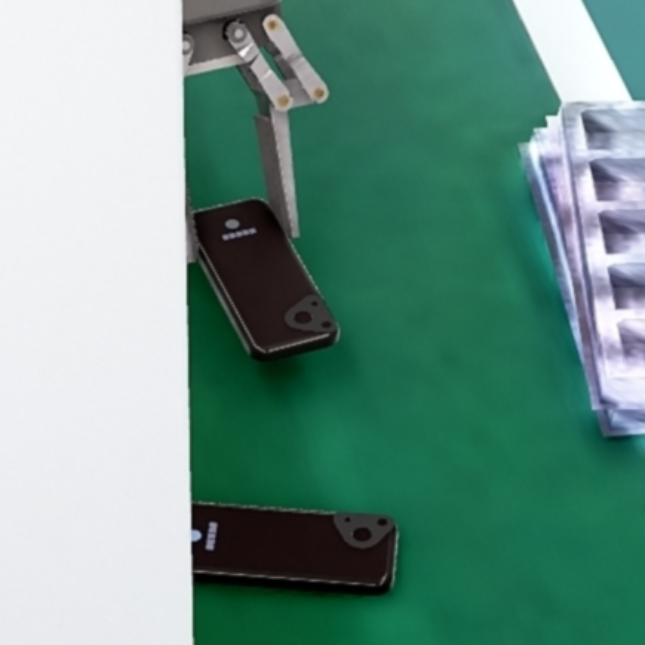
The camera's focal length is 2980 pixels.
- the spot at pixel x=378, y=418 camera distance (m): 1.49
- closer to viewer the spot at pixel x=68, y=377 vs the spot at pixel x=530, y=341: spot at pixel x=68, y=377
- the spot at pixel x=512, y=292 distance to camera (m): 1.56
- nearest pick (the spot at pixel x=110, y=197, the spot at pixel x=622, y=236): spot at pixel x=110, y=197
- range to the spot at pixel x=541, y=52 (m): 1.71
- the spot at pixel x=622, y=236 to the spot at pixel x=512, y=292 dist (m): 0.06
